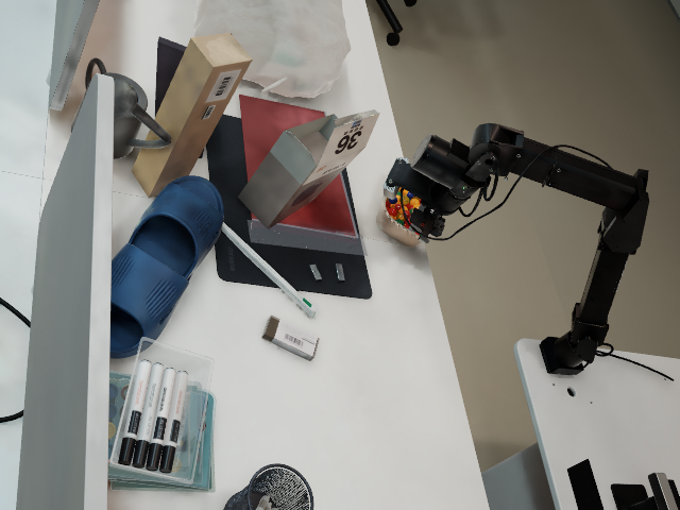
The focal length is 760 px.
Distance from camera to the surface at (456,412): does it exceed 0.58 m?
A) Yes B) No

A

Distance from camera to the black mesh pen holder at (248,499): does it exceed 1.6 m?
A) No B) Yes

A

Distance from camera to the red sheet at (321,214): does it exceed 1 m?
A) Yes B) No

A

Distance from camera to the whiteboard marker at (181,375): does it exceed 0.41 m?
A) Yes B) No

A

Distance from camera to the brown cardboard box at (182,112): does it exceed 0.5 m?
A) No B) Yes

B

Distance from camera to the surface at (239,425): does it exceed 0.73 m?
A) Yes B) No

A

